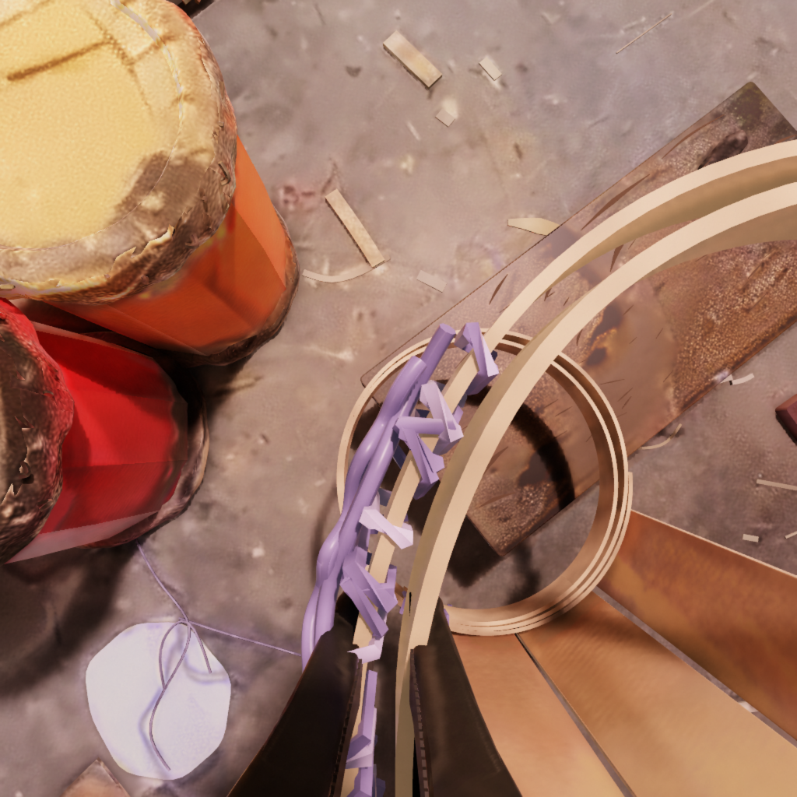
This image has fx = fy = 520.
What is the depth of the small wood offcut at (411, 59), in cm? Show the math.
Actual span ≈ 6.5 cm
Opposite edges: (389, 37), (435, 82)
Span in pixels = √((435 - 389)² + (82 - 37)²) = 64 px
Depth = focal length · actual span / span in pixels = 520 · 6.5 / 64 = 52.8 cm
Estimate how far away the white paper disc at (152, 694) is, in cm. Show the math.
Actual span ≈ 13.2 cm
Opposite edges: (109, 643), (206, 757)
Span in pixels = √((206 - 109)² + (757 - 643)²) = 150 px
Depth = focal length · actual span / span in pixels = 520 · 13.2 / 150 = 45.8 cm
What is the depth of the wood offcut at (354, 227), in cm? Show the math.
Actual span ≈ 8.4 cm
Opposite edges: (330, 192), (379, 263)
Span in pixels = √((379 - 330)² + (263 - 192)²) = 86 px
Depth = focal length · actual span / span in pixels = 520 · 8.4 / 86 = 50.8 cm
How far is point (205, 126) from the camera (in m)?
0.261
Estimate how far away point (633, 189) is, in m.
0.409
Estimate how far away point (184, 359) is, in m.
0.471
